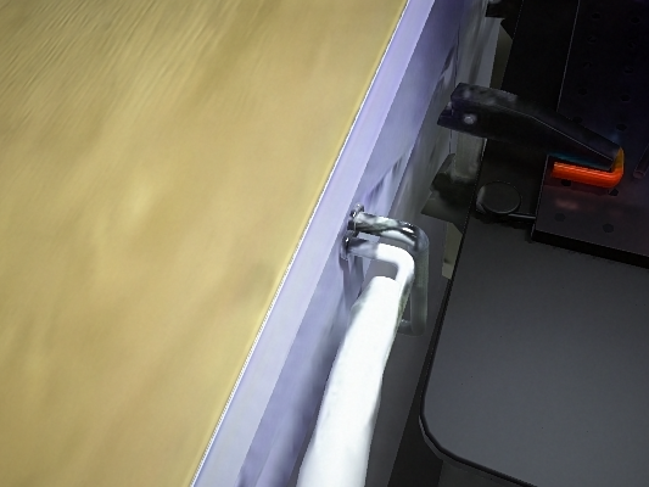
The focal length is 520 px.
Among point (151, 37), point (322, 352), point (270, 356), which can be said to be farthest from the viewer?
point (322, 352)

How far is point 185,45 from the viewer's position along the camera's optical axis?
192 millimetres

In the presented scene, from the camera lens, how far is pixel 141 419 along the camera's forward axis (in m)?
0.124

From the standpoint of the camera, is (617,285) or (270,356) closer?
(270,356)

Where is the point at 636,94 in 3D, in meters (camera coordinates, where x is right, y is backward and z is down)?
(0.200, -0.339, -0.096)

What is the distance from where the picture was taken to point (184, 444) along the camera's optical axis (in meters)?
0.119

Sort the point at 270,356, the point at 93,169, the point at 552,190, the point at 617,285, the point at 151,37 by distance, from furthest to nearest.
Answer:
1. the point at 552,190
2. the point at 617,285
3. the point at 151,37
4. the point at 93,169
5. the point at 270,356

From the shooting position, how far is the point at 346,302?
28.4cm

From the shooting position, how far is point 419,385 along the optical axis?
3.336 ft

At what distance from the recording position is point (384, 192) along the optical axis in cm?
30.6

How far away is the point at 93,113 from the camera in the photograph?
181mm

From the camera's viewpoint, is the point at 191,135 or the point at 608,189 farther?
the point at 608,189

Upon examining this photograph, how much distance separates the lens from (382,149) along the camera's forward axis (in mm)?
278

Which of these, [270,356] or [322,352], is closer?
[270,356]

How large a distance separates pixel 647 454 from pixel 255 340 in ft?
0.722

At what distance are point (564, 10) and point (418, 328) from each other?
27.3 cm

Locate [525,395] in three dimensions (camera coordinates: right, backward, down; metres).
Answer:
(0.103, -0.270, 0.078)

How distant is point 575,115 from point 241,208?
0.273 meters

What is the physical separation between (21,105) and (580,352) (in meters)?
0.281

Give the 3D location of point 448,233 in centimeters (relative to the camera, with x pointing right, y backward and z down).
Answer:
(10.8, -45.7, -0.9)

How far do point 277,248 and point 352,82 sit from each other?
6.4 centimetres

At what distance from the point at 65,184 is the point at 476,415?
0.716ft

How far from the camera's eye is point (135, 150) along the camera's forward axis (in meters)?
0.169
